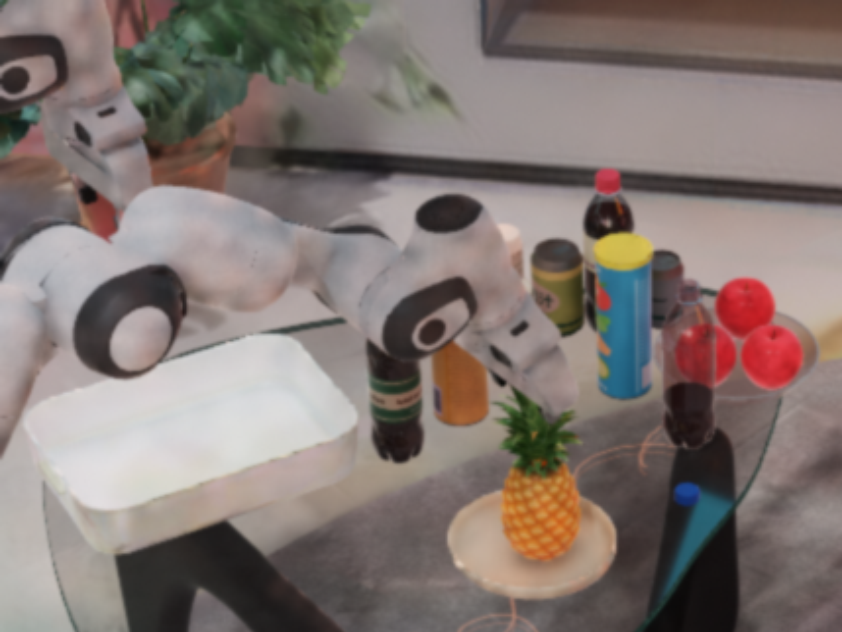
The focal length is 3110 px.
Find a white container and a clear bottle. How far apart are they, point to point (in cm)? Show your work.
White container: pixel (120, 438), depth ~ 376.8 cm
Clear bottle: pixel (697, 354), depth ~ 365.3 cm
Gap across the image ~ 70.5 cm
Depth gap = 376.8 - 365.3 = 11.5 cm
Distance = sqrt(gap across the image**2 + depth gap**2) = sqrt(70.5**2 + 11.5**2) = 71.4 cm
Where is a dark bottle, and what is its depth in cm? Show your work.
Location: (385, 409)
Opposite edges: (369, 401), (421, 398)
Size in pixels = sqrt((421 - 369)**2 + (401 - 398)**2) = 52 px
True size ~ 6.3 cm
Distance from the camera = focal length * true size / size in pixels = 3110 * 6.3 / 52 = 376.8 cm
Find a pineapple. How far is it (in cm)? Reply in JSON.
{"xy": [532, 528], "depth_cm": 351.3}
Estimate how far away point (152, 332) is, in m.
2.935
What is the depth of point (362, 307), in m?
3.253
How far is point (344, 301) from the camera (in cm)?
327.8
